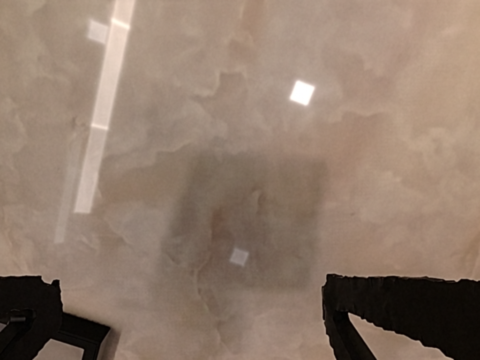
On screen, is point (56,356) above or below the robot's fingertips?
In the image, point (56,356) is below the robot's fingertips.
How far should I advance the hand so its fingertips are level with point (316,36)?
Close to 1.8 cm.
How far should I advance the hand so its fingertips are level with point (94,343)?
Close to 4.7 cm.
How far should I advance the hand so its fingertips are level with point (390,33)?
Close to 1.6 cm.
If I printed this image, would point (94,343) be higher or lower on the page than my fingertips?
In the image, point (94,343) appears lower than the fingertips.
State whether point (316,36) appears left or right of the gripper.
Looks like right.
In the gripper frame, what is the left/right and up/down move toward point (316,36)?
Move the gripper 4.9 cm to the right and 10.1 cm up.
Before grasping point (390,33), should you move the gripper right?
yes
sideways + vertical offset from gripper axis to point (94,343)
To line the gripper up with point (94,343) in its own frame, it should move 6.1 cm to the left and 4.7 cm down.
